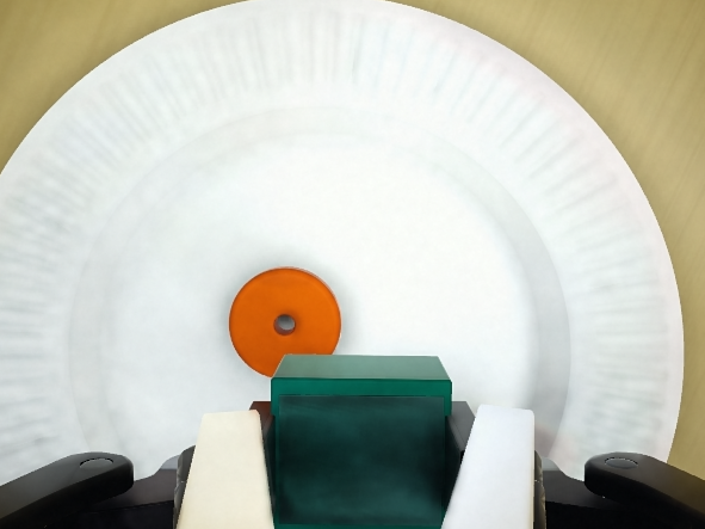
- sensor-to-spot at pixel [338, 282] distance (millimeters): 234
- more distant of the orange ring block at [264, 305] / the large teal block at [360, 456]: orange ring block
- farther object (the spot at pixel [500, 389] | the spot at pixel [500, 428]): spot at pixel [500, 389]
- the spot at pixel [179, 200] observed depth (millimeters): 232
- the spot at pixel [174, 94] depth value (millimeters): 216
- the spot at pixel [515, 488] distance from viewpoint (millimeters): 88
- the large teal block at [360, 456] / the orange ring block at [264, 305] distance (millimeters): 78
